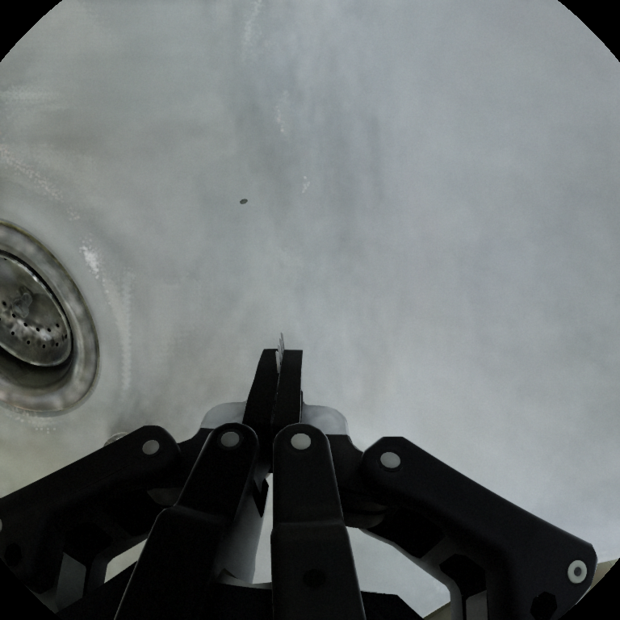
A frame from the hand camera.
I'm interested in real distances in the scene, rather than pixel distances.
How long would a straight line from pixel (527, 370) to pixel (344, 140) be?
9.5 centimeters
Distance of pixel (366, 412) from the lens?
18.6 centimeters
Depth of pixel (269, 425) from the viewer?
6.1 centimeters
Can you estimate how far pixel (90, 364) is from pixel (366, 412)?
17.7 centimeters
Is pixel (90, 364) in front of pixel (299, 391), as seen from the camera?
no
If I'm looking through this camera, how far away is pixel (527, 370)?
6.2 centimeters
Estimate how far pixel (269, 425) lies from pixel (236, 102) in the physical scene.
10.3 centimeters
